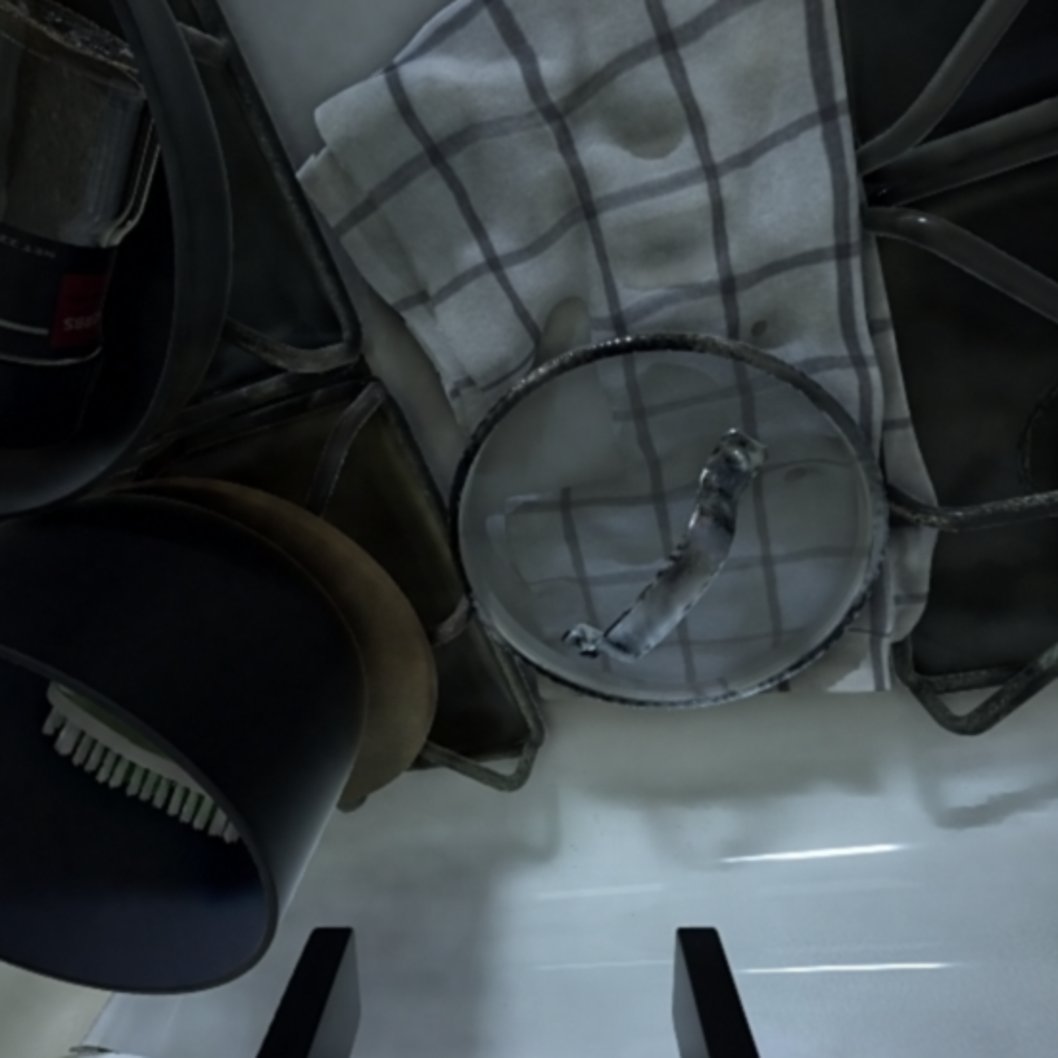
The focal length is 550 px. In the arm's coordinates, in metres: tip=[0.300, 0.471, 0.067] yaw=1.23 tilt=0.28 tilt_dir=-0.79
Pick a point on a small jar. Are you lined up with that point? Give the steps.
Small jar: at (12, 240)
Going straight down, the gripper lands at: (568, 575)
Error right in the picture ≈ -0.142 m
Error up in the picture ≈ 0.123 m
Picture right, in the arm's axes = (cos(yaw), sin(yaw)) = (cos(1.23), sin(1.23)) = (0.334, 0.942)
Picture up, in the arm's axes = (-sin(yaw), cos(yaw)) = (-0.942, 0.334)
Move = error right × picture right + error up × picture up = -0.142 × (0.334, 0.942) + 0.123 × (-0.942, 0.334) = (-0.163, -0.093) m
Target = tip + move = (0.300, 0.471) + (-0.163, -0.093) = (0.137, 0.378) m
Distance to move = √((-0.163)² + (-0.093)²) = 0.188 m
Lined up (within 0.02 m)? 0.188 ≥ 0.02, so no
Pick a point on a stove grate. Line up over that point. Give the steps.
Stove grate: at (338, 392)
Going straight down, the gripper lands at: (568, 575)
Error right in the picture ≈ -0.099 m
Error up in the picture ≈ 0.065 m
Picture right, in the arm's axes = (cos(yaw), sin(yaw)) = (cos(1.23), sin(1.23)) = (0.334, 0.942)
Picture up, in the arm's axes = (-sin(yaw), cos(yaw)) = (-0.942, 0.334)
Move = error right × picture right + error up × picture up = -0.099 × (0.334, 0.942) + 0.065 × (-0.942, 0.334) = (-0.094, -0.072) m
Target = tip + move = (0.300, 0.471) + (-0.094, -0.072) = (0.206, 0.399) m
Distance to move = √((-0.094)² + (-0.072)²) = 0.118 m
Lined up before moving (within 0.02 m)? 0.118 ≥ 0.02, so no
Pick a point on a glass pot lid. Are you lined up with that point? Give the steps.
Glass pot lid: at (721, 457)
Going straight down, the gripper lands at: (568, 575)
Error right in the picture ≈ 0.052 m
Error up in the picture ≈ 0.054 m
Picture right, in the arm's axes = (cos(yaw), sin(yaw)) = (cos(1.23), sin(1.23)) = (0.334, 0.942)
Picture up, in the arm's axes = (-sin(yaw), cos(yaw)) = (-0.942, 0.334)
Move = error right × picture right + error up × picture up = 0.052 × (0.334, 0.942) + 0.054 × (-0.942, 0.334) = (-0.033, 0.067) m
Target = tip + move = (0.300, 0.471) + (-0.033, 0.067) = (0.267, 0.538) m
Distance to move = √((-0.033)² + 0.067²) = 0.075 m
Lined up (within 0.02 m)? 0.075 ≥ 0.02, so no
